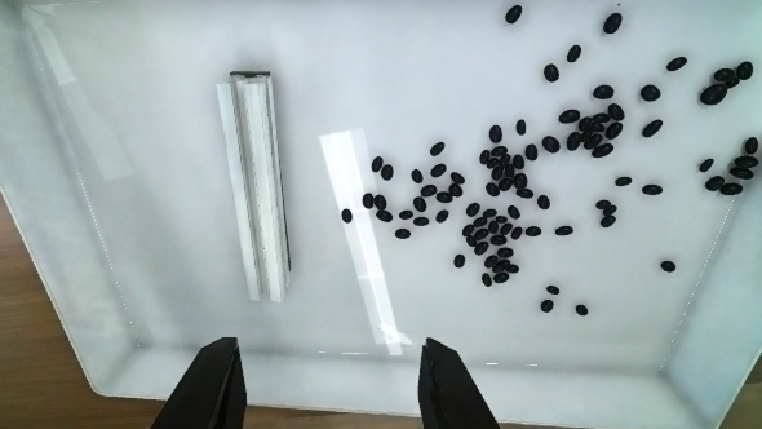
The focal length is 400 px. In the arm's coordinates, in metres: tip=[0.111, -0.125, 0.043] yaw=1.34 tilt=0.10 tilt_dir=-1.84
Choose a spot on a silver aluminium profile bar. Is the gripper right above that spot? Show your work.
Silver aluminium profile bar: pixel (252, 111)
Where the gripper would land: (357, 203)
Error right in the image ≈ -0.046 m
Error up in the image ≈ 0.058 m
Image right, in the arm's axes = (cos(yaw), sin(yaw)) = (cos(1.34), sin(1.34)) = (0.229, 0.973)
Image up, in the arm's axes = (-sin(yaw), cos(yaw)) = (-0.973, 0.229)
Move = error right * image right + error up * image up = -0.046 * (0.229, 0.973) + 0.058 * (-0.973, 0.229) = (-0.067, -0.031) m
New position = tip + move = (0.111, -0.125) + (-0.067, -0.031) = (0.044, -0.156) m
Distance to move = sqrt((-0.067)^2 + (-0.031)^2) = 0.074 m
Lined up (within 0.02 m)? 0.074 >= 0.02, so no
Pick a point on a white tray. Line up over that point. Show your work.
White tray: pixel (346, 48)
Where the gripper would land: (357, 203)
Error right in the image ≈ -0.006 m
Error up in the image ≈ 0.082 m
Image right, in the arm's axes = (cos(yaw), sin(yaw)) = (cos(1.34), sin(1.34)) = (0.229, 0.973)
Image up, in the arm's axes = (-sin(yaw), cos(yaw)) = (-0.973, 0.229)
Move = error right * image right + error up * image up = -0.006 * (0.229, 0.973) + 0.082 * (-0.973, 0.229) = (-0.081, 0.013) m
New position = tip + move = (0.111, -0.125) + (-0.081, 0.013) = (0.030, -0.112) m
Distance to move = sqrt((-0.081)^2 + 0.013^2) = 0.082 m
Lined up before the move (within 0.02 m)? 0.082 >= 0.02, so no
